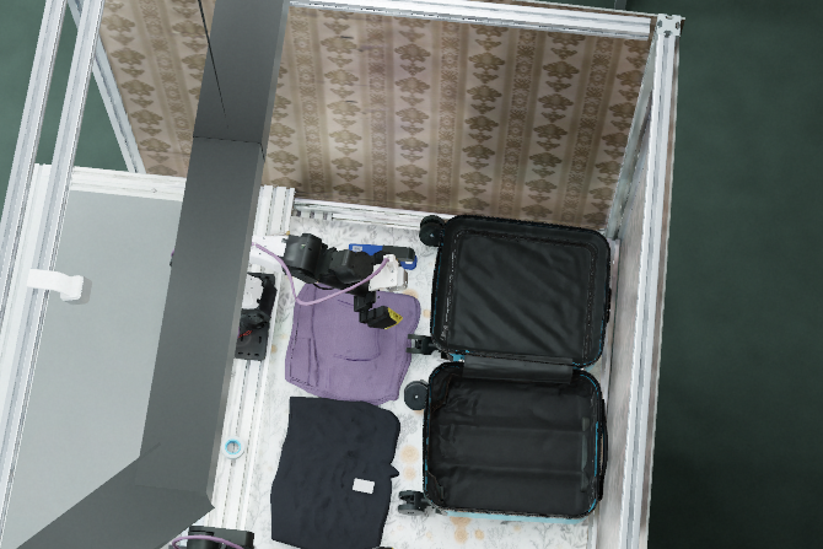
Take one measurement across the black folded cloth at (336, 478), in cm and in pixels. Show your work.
True size: about 24.6 cm
Endpoints: (277, 466), (391, 489)
Apparent size = sqrt((391 - 277)^2 + (489 - 466)^2) = 116 px
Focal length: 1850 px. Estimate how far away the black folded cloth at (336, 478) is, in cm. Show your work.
Distance = focal length * true size / apparent size = 1850 * 24.6 / 116 = 392.3 cm
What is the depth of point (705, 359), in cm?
482.2
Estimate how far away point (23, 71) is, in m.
5.145
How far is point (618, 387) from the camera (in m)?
3.847
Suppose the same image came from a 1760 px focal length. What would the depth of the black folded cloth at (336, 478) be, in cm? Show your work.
Distance = focal length * true size / apparent size = 1760 * 24.6 / 116 = 373.2 cm
